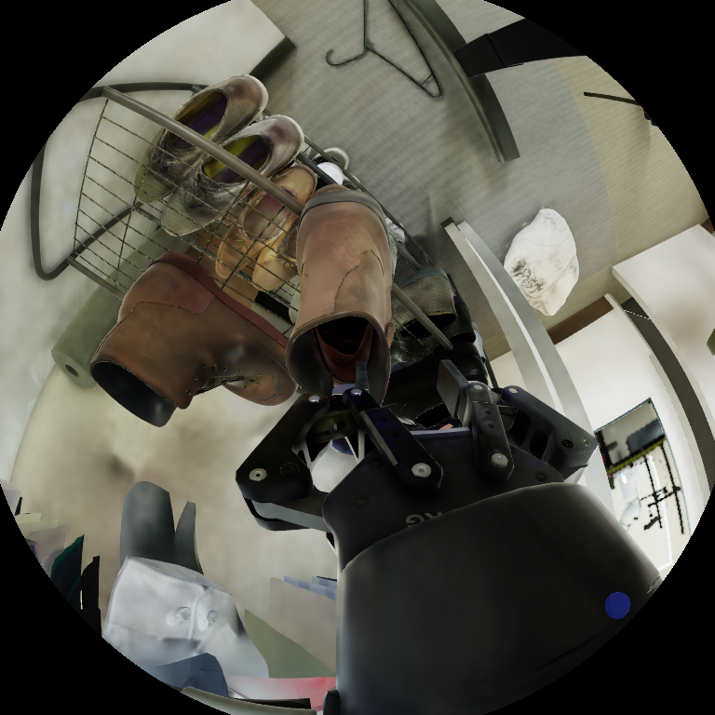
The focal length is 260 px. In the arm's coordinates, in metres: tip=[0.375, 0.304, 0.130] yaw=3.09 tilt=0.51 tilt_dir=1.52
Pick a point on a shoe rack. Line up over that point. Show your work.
Shoe rack: pixel (182, 132)
Where the gripper would land: (386, 279)
Offset right in the picture: about -0.193 m
Offset up in the picture: about 0.163 m
Picture right, in the arm's axes = (cos(yaw), sin(yaw)) = (cos(3.09), sin(3.09)) = (-0.999, 0.052)
Picture up, in the arm's axes = (-sin(yaw), cos(yaw)) = (-0.052, -0.999)
Move = offset right * picture right + offset up * picture up = -0.193 * (-0.999, 0.052) + 0.163 * (-0.052, -0.999) = (0.184, -0.173) m
Target = tip + move = (0.375, 0.304) + (0.184, -0.173) = (0.559, 0.131) m
Length of the move = sqrt(0.184^2 + (-0.173)^2) = 0.253 m
Lined up before the move (within 0.02 m)? 0.253 >= 0.02, so no
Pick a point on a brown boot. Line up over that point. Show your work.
Brown boot: pixel (238, 347)
Where the gripper would land: (386, 279)
Offset right in the picture: about -0.172 m
Offset up in the picture: about -0.083 m
Picture right, in the arm's axes = (cos(yaw), sin(yaw)) = (cos(3.09), sin(3.09)) = (-0.999, 0.052)
Picture up, in the arm's axes = (-sin(yaw), cos(yaw)) = (-0.052, -0.999)
Move = offset right * picture right + offset up * picture up = -0.172 * (-0.999, 0.052) + (-0.083) * (-0.052, -0.999) = (0.176, 0.074) m
Target = tip + move = (0.375, 0.304) + (0.176, 0.074) = (0.551, 0.378) m
Length of the move = sqrt(0.176^2 + 0.074^2) = 0.191 m
Lined up before the move (within 0.02 m)? 0.191 >= 0.02, so no
